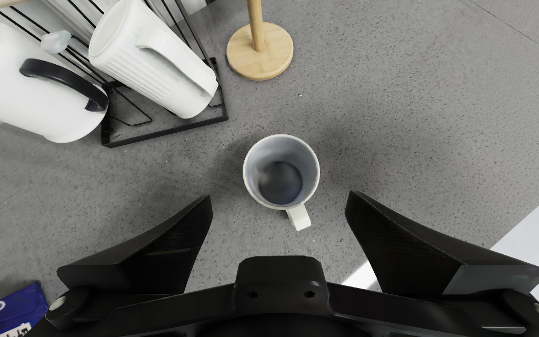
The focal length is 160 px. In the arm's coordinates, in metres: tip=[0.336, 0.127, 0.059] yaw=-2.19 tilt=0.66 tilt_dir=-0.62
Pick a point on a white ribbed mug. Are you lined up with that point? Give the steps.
White ribbed mug: pixel (132, 29)
Spot straight below the gripper: (278, 204)
Gap right in the picture ≈ -0.115 m
Gap up in the picture ≈ 0.144 m
Picture right, in the arm's axes = (cos(yaw), sin(yaw)) = (cos(-2.19), sin(-2.19)) = (-0.580, -0.814)
Picture up, in the arm's axes = (-sin(yaw), cos(yaw)) = (0.814, -0.580)
Move = gap right × picture right + gap up × picture up = -0.115 × (-0.580, -0.814) + 0.144 × (0.814, -0.580) = (0.184, 0.010) m
Target = tip + move = (0.336, 0.127) + (0.184, 0.010) = (0.520, 0.137) m
Distance to move = √(0.184² + 0.010²) = 0.184 m
Lined up (within 0.02 m)? 0.184 ≥ 0.02, so no
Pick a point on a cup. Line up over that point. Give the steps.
Cup: pixel (280, 167)
Spot straight below the gripper: (278, 204)
Gap right in the picture ≈ 0.008 m
Gap up in the picture ≈ 0.058 m
Picture right, in the arm's axes = (cos(yaw), sin(yaw)) = (cos(-2.19), sin(-2.19)) = (-0.580, -0.814)
Picture up, in the arm's axes = (-sin(yaw), cos(yaw)) = (0.814, -0.580)
Move = gap right × picture right + gap up × picture up = 0.008 × (-0.580, -0.814) + 0.058 × (0.814, -0.580) = (0.043, -0.040) m
Target = tip + move = (0.336, 0.127) + (0.043, -0.040) = (0.379, 0.087) m
Distance to move = √(0.043² + (-0.040)²) = 0.059 m
Lined up to begin with (within 0.02 m)? 0.059 ≥ 0.02, so no
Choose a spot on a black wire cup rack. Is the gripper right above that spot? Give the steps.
Black wire cup rack: pixel (59, 42)
Spot straight below the gripper: (278, 204)
Gap right in the picture ≈ -0.185 m
Gap up in the picture ≈ 0.142 m
Picture right, in the arm's axes = (cos(yaw), sin(yaw)) = (cos(-2.19), sin(-2.19)) = (-0.580, -0.814)
Picture up, in the arm's axes = (-sin(yaw), cos(yaw)) = (0.814, -0.580)
Move = gap right × picture right + gap up × picture up = -0.185 × (-0.580, -0.814) + 0.142 × (0.814, -0.580) = (0.223, 0.068) m
Target = tip + move = (0.336, 0.127) + (0.223, 0.068) = (0.559, 0.195) m
Distance to move = √(0.223² + 0.068²) = 0.233 m
Lined up (within 0.02 m)? 0.233 ≥ 0.02, so no
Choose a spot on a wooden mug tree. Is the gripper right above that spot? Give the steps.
Wooden mug tree: pixel (268, 47)
Spot straight below the gripper: (278, 204)
Gap right in the picture ≈ -0.006 m
Gap up in the picture ≈ 0.293 m
Picture right, in the arm's axes = (cos(yaw), sin(yaw)) = (cos(-2.19), sin(-2.19)) = (-0.580, -0.814)
Picture up, in the arm's axes = (-sin(yaw), cos(yaw)) = (0.814, -0.580)
Move = gap right × picture right + gap up × picture up = -0.006 × (-0.580, -0.814) + 0.293 × (0.814, -0.580) = (0.242, -0.165) m
Target = tip + move = (0.336, 0.127) + (0.242, -0.165) = (0.578, -0.038) m
Distance to move = √(0.242² + (-0.165)²) = 0.293 m
Lined up (within 0.02 m)? 0.293 ≥ 0.02, so no
